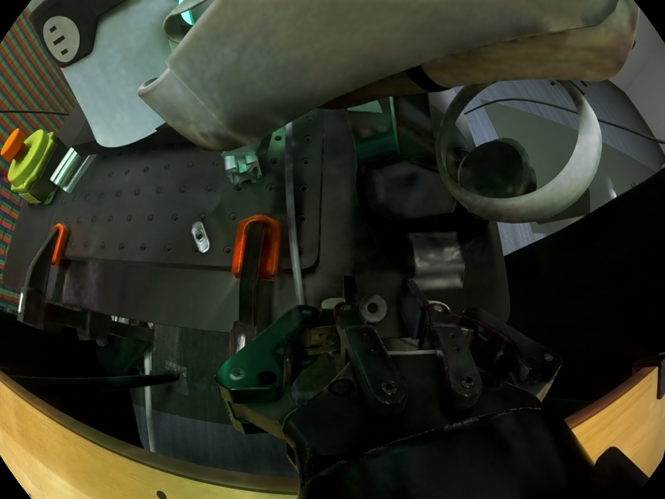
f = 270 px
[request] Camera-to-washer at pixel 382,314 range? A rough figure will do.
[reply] 7 in
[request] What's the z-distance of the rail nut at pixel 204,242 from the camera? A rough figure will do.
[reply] 7 in
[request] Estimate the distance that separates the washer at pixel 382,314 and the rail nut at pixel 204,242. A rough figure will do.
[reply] 5 in
